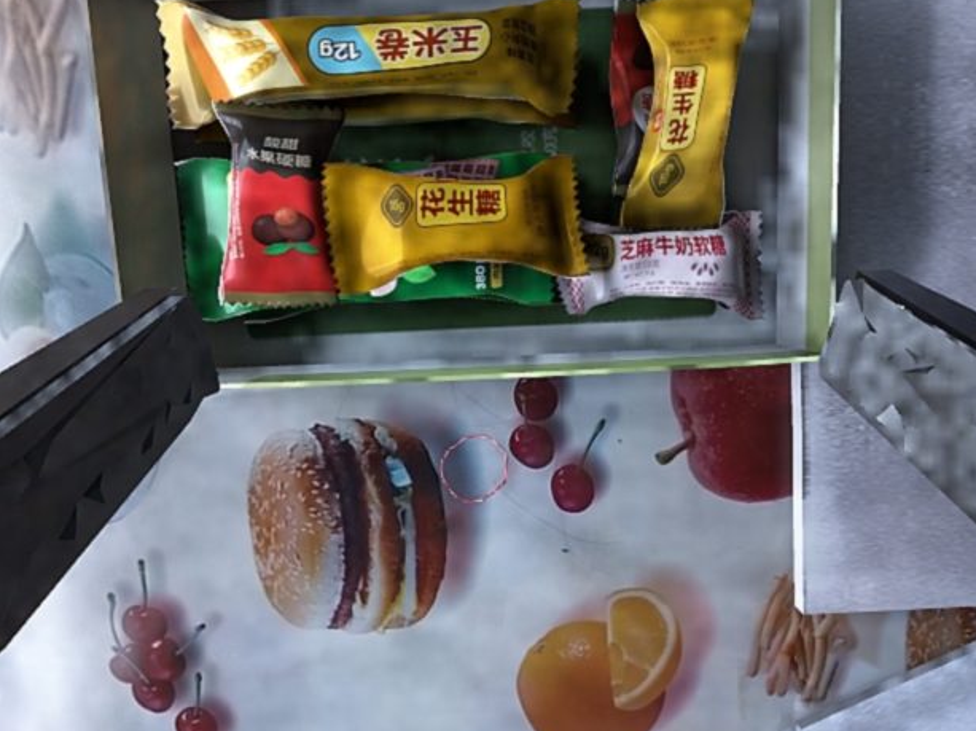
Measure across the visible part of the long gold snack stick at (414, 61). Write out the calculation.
Real size ≈ 14.0 cm
Edges: (167, 63), (577, 60)
Size in the image = √((577 − 167)² + (63 − 60)²) = 410 px
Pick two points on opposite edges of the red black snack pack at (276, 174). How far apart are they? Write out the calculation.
Real size ≈ 6.6 cm
Edges: (271, 303), (279, 105)
Size in the image = √((279 − 271)² + (303 − 105)²) = 198 px
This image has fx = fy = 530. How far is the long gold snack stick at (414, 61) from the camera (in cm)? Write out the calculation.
Depth = focal length × real size ÷ size in the image = 530 × 14.0 ÷ 410 = 18.1 cm
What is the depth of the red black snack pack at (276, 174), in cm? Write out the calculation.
Depth = focal length × real size ÷ size in the image = 530 × 6.6 ÷ 198 = 17.7 cm
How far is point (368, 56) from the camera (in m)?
0.168
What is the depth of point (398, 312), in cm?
21.8
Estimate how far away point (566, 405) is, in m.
0.225
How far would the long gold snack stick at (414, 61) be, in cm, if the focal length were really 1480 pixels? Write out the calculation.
Depth = focal length × real size ÷ size in the image = 1480 × 14.0 ÷ 410 = 50.5 cm
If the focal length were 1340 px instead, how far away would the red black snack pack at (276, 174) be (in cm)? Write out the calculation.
Depth = focal length × real size ÷ size in the image = 1340 × 6.6 ÷ 198 = 44.7 cm
